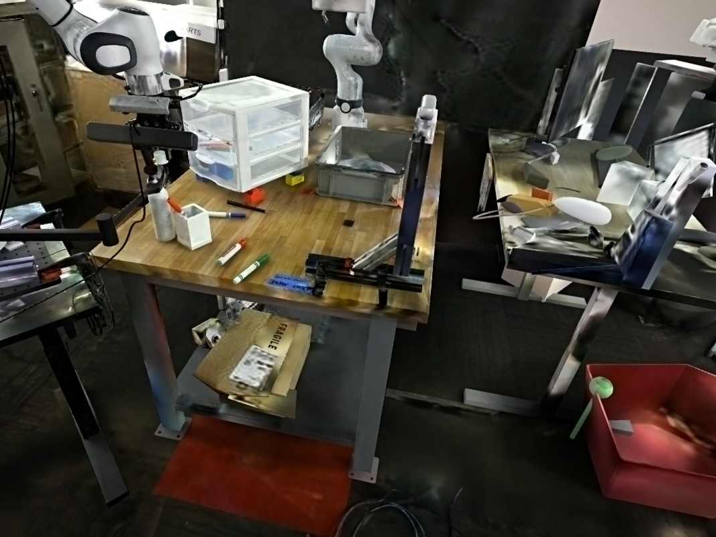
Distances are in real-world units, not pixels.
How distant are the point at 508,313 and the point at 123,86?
8.099 feet

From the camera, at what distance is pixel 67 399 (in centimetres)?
135.7

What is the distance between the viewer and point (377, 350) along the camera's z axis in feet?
4.010

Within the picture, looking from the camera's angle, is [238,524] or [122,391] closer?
[238,524]

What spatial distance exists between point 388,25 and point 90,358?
1995 mm

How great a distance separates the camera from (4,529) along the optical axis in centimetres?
131.4

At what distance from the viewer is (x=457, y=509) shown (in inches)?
58.47

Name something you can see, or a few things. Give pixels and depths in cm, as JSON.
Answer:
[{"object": "white box", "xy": [195, 225], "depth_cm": 120.5}, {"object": "grey plastic bin", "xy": [390, 152], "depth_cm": 181.3}, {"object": "white spray can", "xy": [160, 211], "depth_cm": 120.2}]

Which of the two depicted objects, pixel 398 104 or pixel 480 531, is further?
pixel 398 104

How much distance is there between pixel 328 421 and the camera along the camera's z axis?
1532 millimetres

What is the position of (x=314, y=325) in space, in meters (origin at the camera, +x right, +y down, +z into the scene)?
(-0.184, 0.240, 1.907)

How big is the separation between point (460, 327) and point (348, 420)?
0.872 metres

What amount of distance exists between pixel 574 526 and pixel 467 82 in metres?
1.902

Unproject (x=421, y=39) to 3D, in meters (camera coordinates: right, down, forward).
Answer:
(0.298, -1.084, 2.181)

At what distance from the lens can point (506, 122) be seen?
2.357 meters

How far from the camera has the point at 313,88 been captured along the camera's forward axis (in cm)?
210.6

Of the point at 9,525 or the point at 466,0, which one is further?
the point at 466,0

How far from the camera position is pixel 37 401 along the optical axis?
1672 millimetres
